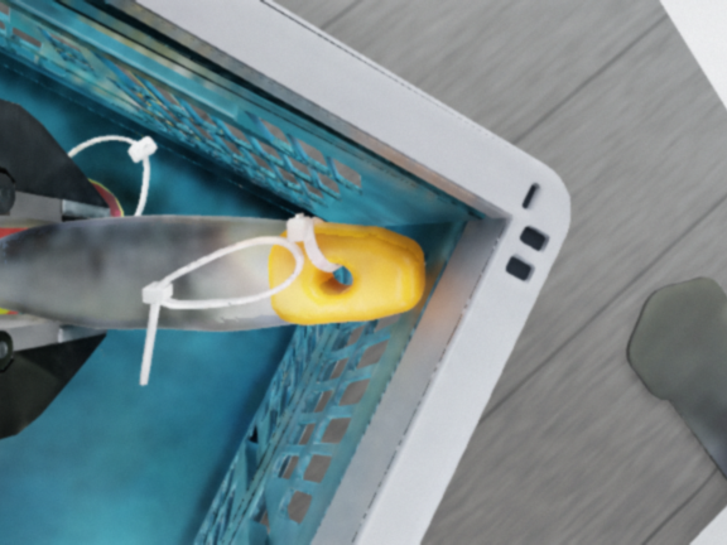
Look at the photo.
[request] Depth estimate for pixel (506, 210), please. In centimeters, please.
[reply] About 9.5 cm.
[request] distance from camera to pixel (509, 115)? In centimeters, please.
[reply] It's roughly 25.3 cm from the lens.
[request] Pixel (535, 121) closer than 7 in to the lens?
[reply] no
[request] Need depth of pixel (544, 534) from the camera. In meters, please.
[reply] Roughly 0.268 m.
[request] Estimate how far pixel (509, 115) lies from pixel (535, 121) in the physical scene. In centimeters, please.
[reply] My estimate is 1.2 cm.
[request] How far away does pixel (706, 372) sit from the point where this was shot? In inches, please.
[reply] The camera is 10.9 in from pixel (706, 372).
